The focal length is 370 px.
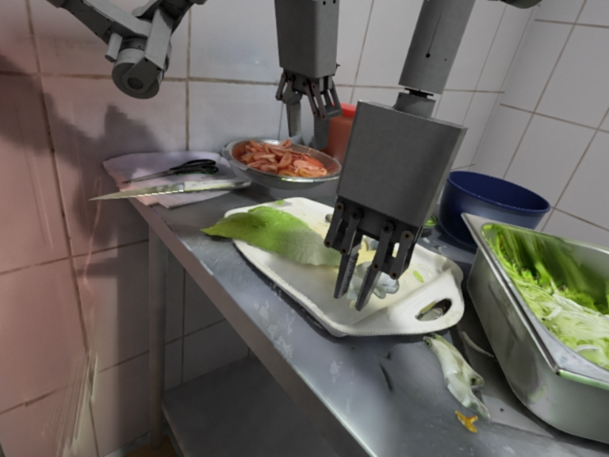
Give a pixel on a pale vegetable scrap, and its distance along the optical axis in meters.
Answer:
[450, 362], 0.409 meters

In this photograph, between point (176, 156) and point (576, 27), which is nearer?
point (176, 156)

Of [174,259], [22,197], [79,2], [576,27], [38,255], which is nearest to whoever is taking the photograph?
[79,2]

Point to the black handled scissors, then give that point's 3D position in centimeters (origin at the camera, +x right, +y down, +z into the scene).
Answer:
(194, 168), at (-22.5, -12.2, 75.6)

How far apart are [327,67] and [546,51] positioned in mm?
1561

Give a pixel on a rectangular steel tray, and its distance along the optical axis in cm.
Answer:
(540, 378), 35.8 cm

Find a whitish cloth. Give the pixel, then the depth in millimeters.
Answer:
(142, 165), 737 millimeters

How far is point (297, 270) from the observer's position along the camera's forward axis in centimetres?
51.7

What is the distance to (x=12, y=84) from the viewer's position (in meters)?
0.57

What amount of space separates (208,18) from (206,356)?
3.103 ft

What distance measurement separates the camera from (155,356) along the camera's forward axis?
937 millimetres

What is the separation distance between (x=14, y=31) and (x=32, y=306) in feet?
1.65

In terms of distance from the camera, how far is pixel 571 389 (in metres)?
0.34

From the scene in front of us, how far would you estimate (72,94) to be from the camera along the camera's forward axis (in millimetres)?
624

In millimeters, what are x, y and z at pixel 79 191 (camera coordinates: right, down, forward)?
(-428, -70, 701)

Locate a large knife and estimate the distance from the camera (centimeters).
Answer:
(221,186), 70.4 centimeters

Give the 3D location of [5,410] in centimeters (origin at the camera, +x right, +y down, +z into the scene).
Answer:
(-65.6, 39.8, 80.3)

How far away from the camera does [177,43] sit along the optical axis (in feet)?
2.29

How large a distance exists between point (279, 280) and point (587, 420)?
33.4 centimetres

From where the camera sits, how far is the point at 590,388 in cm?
32.8

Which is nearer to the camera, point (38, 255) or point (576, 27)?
point (38, 255)

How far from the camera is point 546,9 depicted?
1.58 m
